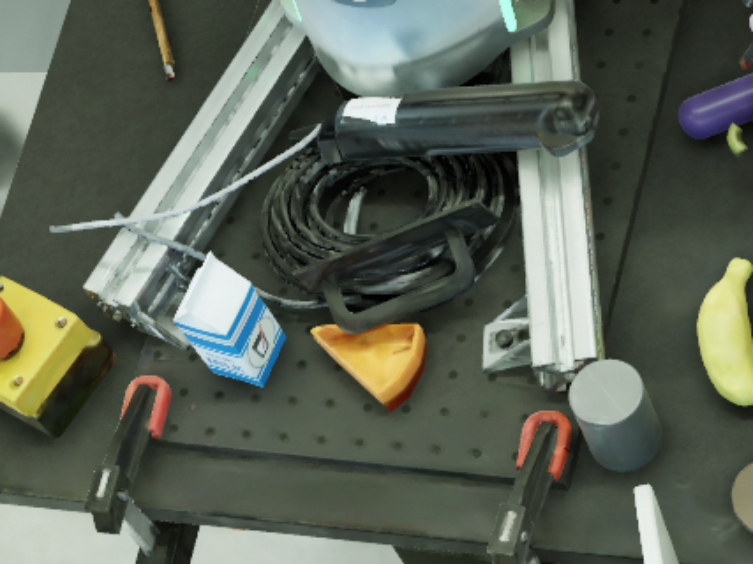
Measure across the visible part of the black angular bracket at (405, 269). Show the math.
Actual span ≈ 5.4 cm
Edge pixels: (390, 232), (421, 310)
Span in pixels = √((421 − 390)² + (310 − 232)²) = 84 px
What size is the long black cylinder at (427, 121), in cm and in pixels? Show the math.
Actual span ≈ 18.4 cm
Edge pixels: (321, 125), (599, 117)
Span in pixels = √((599 − 321)² + (125 − 117)²) = 278 px
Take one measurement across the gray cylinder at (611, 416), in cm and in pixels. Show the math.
Actual span ≈ 4.3 cm
Edge pixels: (581, 429), (650, 401)
Span in pixels = √((650 − 581)² + (429 − 401)²) = 74 px
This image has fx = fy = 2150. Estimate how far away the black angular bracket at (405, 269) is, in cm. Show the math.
Depth = focal length × actual span / span in pixels = 2150 × 5.4 / 84 = 138.2 cm
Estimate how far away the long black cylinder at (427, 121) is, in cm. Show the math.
Depth = focal length × actual span / span in pixels = 2150 × 18.4 / 278 = 142.3 cm
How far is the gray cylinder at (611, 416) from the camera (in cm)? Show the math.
Depth = focal length × actual span / span in pixels = 2150 × 4.3 / 74 = 124.9 cm
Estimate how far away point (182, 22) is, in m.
1.559
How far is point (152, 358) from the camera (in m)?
1.417
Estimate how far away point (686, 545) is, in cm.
126.2
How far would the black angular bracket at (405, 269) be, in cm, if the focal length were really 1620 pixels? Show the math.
Depth = focal length × actual span / span in pixels = 1620 × 5.4 / 84 = 104.1 cm
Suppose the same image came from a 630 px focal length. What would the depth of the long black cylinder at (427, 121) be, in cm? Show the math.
Depth = focal length × actual span / span in pixels = 630 × 18.4 / 278 = 41.7 cm
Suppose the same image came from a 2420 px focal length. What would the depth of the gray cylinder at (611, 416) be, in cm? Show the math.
Depth = focal length × actual span / span in pixels = 2420 × 4.3 / 74 = 140.6 cm
